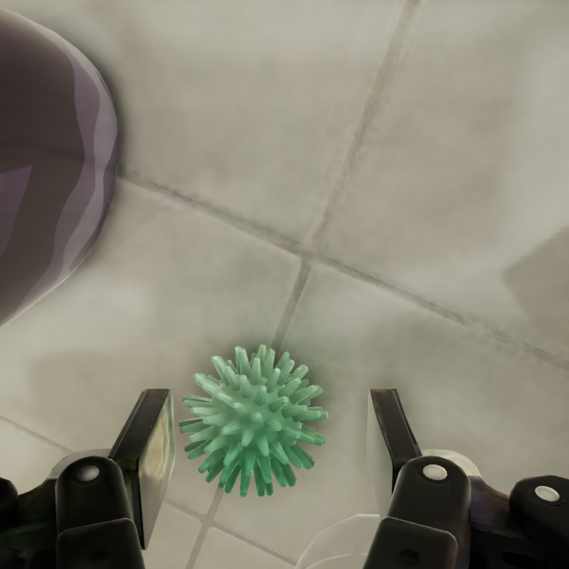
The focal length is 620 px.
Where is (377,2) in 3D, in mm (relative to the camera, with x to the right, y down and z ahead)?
(20, -61, 136)

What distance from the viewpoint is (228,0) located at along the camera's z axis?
0.474 feet

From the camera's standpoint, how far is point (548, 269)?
14.9 centimetres

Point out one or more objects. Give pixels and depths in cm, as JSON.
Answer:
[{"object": "small green spiky ball", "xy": [244, 402], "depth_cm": 15.9}]

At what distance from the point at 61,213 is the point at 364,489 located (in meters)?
0.12

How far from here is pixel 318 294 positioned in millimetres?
170

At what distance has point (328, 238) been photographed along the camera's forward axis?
0.16 meters

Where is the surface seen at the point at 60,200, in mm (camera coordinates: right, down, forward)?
(-54, -20, 151)

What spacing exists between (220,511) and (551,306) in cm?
13.1

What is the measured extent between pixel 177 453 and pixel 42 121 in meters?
0.12

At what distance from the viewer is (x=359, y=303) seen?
0.17 metres

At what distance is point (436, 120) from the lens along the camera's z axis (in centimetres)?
14.2

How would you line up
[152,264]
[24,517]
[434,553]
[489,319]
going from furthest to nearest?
[152,264] → [489,319] → [24,517] → [434,553]

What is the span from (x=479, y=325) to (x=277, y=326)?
5.5cm

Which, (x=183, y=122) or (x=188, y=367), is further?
(x=188, y=367)

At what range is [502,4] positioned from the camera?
129 millimetres

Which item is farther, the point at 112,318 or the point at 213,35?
the point at 112,318

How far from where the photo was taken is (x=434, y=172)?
147 millimetres
